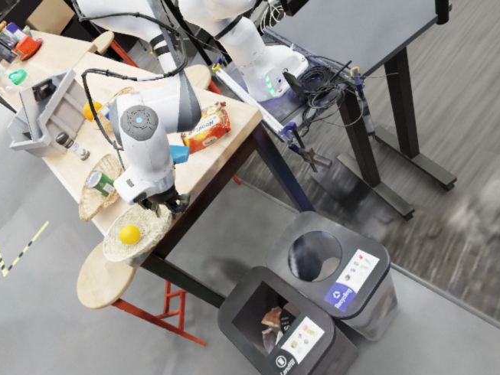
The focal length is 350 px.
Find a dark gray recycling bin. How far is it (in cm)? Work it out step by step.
Pixel: (353, 263)
Edges: (317, 305), (363, 235)
Apparent span = √((363 − 317)² + (305 − 235)²) = 84 px
True span ≈ 28.3 cm
Distance = focal length × true span ÷ apparent span = 350 × 28.3 ÷ 84 = 117.9 cm
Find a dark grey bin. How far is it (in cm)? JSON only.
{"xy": [303, 355], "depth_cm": 107.1}
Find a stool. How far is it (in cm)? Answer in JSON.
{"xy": [106, 280], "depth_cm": 144.1}
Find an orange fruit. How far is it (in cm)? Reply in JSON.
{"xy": [135, 235], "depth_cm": 95.2}
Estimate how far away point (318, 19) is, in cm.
126.9
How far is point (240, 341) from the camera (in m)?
1.195
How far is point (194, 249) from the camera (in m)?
2.256
